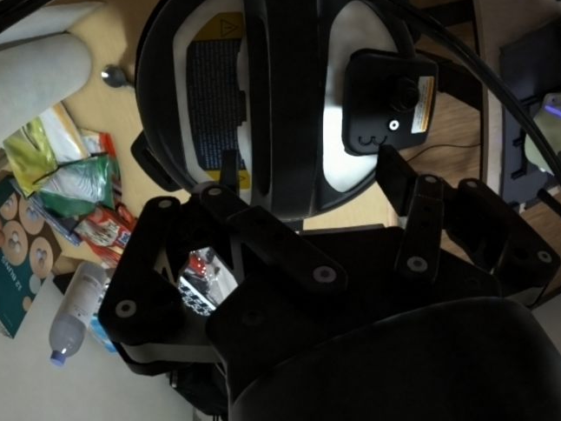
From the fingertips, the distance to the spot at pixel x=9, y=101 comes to 33.3 centimeters.
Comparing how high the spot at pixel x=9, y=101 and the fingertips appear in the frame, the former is higher.
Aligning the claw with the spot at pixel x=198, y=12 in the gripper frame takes 6.8 centimeters left and 7.9 centimeters up.
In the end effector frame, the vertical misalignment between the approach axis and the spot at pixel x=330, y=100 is 0.5 centimeters up.
